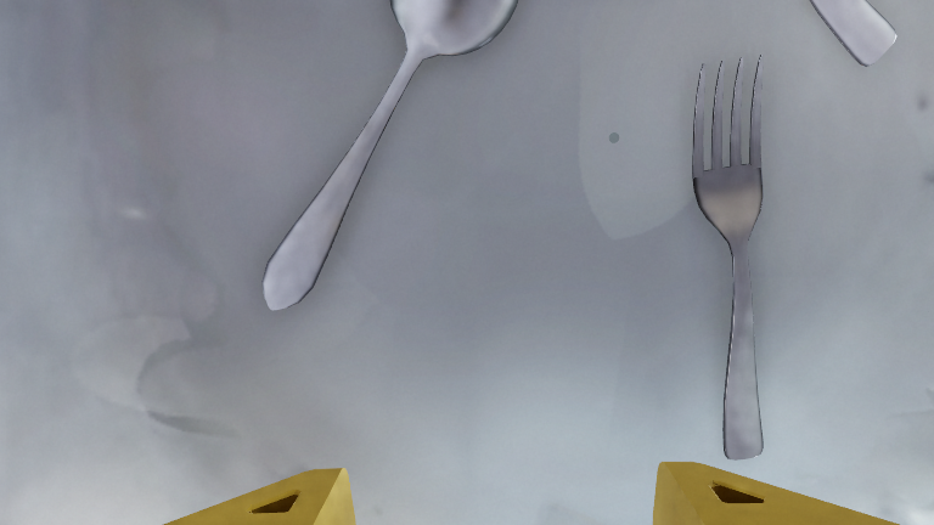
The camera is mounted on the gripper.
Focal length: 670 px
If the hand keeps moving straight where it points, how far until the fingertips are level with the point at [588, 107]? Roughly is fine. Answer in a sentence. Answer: Ignoring sideways offset, the point at [588, 107] is ahead of the fingertips along the tool axis by 18 cm.
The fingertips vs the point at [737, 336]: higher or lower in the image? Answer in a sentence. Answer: The fingertips are lower in the image.
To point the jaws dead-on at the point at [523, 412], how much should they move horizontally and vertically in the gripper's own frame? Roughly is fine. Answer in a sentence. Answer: To center the point at [523, 412] on the tool axis, the gripper moves 2 cm right and 12 cm down.
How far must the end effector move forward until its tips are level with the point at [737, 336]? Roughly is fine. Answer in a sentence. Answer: Along the gripper's pointing direction, the point at [737, 336] lies ahead of the fingertips by 16 cm.
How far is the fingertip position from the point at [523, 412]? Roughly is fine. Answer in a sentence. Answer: The point at [523, 412] is located 19 cm from the end effector's fingertips.
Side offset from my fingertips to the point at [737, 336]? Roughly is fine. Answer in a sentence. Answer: The lateral move that lines the hand up with the point at [737, 336] is 10 cm right.
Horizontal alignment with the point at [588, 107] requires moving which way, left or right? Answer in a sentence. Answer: For alignment with the point at [588, 107], the direction of travel is right.
